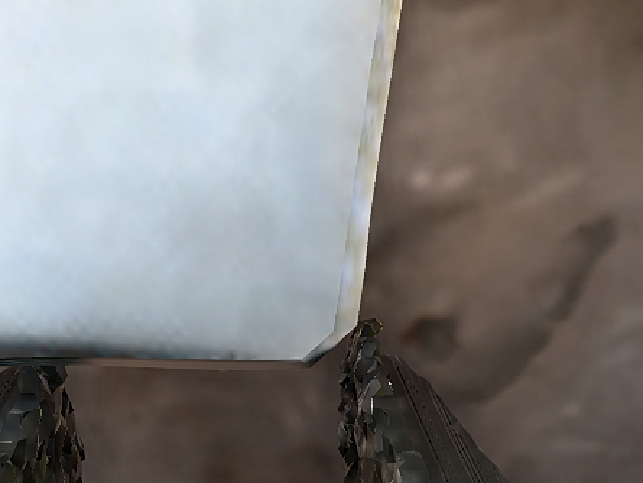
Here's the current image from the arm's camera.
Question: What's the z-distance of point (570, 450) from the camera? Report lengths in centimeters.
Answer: 12.8

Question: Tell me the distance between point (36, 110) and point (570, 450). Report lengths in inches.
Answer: 3.2

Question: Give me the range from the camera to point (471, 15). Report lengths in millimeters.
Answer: 109

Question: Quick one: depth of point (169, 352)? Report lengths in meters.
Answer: 0.078

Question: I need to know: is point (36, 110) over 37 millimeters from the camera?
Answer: Yes.

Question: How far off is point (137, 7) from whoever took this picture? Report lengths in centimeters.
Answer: 7.0

